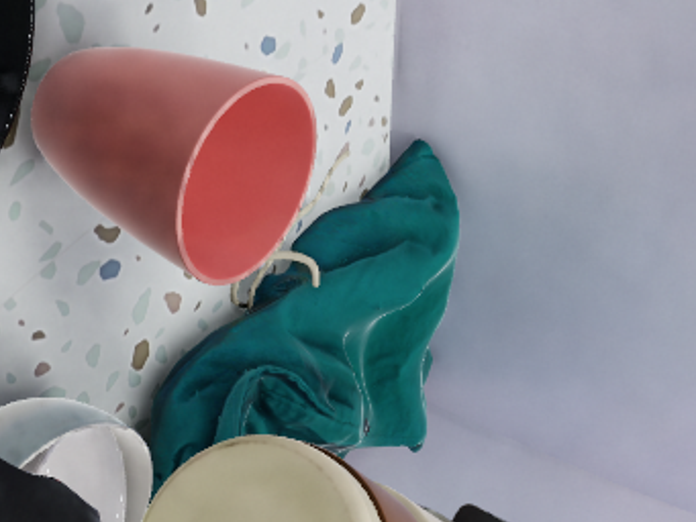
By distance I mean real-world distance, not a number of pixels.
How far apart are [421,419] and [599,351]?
0.645 ft

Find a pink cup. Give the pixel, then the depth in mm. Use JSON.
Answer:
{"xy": [160, 147], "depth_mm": 205}

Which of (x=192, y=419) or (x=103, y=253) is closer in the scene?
(x=103, y=253)

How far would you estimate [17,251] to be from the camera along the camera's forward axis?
0.913ft

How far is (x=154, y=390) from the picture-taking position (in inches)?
16.24

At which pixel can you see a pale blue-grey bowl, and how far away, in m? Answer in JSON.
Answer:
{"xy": [25, 437], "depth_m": 0.243}

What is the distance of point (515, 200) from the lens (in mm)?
587

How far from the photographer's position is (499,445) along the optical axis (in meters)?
0.836

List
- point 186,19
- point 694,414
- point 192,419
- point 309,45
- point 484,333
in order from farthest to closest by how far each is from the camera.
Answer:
point 484,333 → point 694,414 → point 309,45 → point 192,419 → point 186,19

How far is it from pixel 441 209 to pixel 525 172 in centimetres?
8.0

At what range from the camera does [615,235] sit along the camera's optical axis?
54.7 centimetres

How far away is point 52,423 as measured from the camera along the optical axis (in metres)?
0.254

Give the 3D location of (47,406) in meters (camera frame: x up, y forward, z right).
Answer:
(-0.063, 0.265, -0.131)

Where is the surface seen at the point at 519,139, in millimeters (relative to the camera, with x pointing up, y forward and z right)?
(103, 542, 143)

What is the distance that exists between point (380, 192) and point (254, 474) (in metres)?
0.433

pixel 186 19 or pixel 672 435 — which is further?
pixel 672 435

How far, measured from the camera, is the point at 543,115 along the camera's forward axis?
51.3cm

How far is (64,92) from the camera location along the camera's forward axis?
0.236m

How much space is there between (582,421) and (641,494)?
156 millimetres
